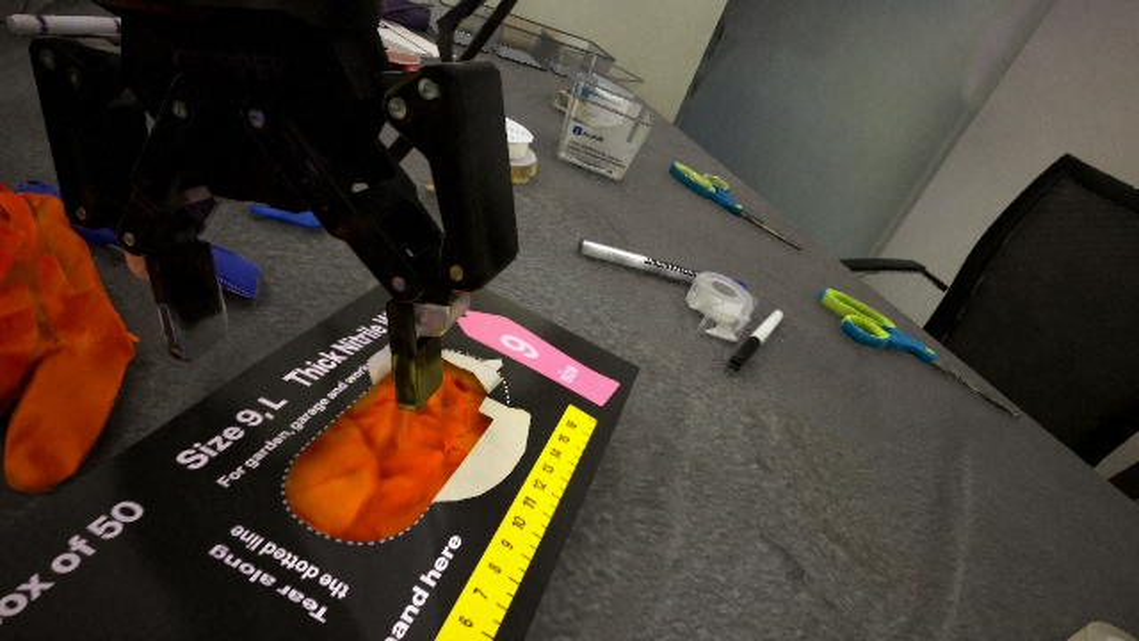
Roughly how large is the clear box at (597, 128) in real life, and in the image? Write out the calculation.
Physical size ≈ 9.0 cm
Endpoints: (566, 116), (640, 146)
Size in the image = √((640 − 566)² + (146 − 116)²) = 80 px
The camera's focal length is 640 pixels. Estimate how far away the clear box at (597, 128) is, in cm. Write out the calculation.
Depth = focal length × physical size ÷ size in the image = 640 × 9.0 ÷ 80 = 72.0 cm
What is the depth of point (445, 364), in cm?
27.6
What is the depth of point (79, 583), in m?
0.155
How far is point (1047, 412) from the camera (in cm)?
119.8
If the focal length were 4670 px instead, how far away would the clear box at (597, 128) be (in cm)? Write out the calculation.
Depth = focal length × physical size ÷ size in the image = 4670 × 9.0 ÷ 80 = 525.4 cm
